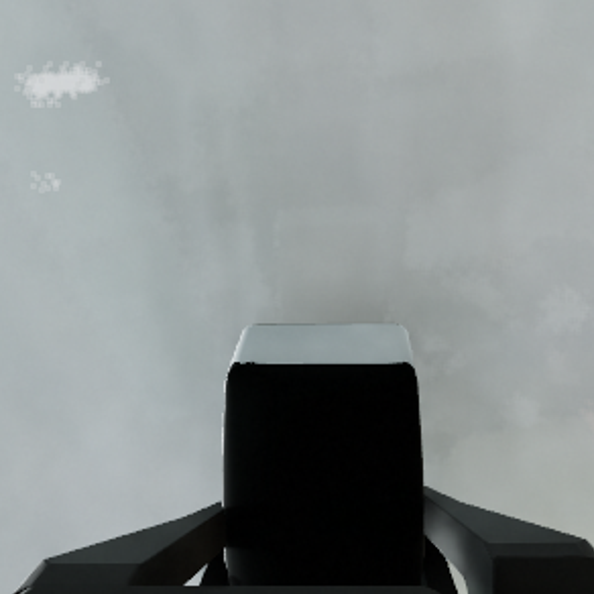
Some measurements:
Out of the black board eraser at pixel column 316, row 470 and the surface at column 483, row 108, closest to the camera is the black board eraser at pixel column 316, row 470.
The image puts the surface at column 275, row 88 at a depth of 17 cm.
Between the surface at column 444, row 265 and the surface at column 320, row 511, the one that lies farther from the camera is the surface at column 444, row 265.
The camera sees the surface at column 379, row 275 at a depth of 20 cm.
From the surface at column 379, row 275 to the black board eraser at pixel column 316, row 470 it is 8 cm.
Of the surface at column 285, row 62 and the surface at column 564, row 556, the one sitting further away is the surface at column 285, row 62.
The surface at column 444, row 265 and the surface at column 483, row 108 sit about 6 cm from each other.
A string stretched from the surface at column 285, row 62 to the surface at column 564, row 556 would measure 15 cm.
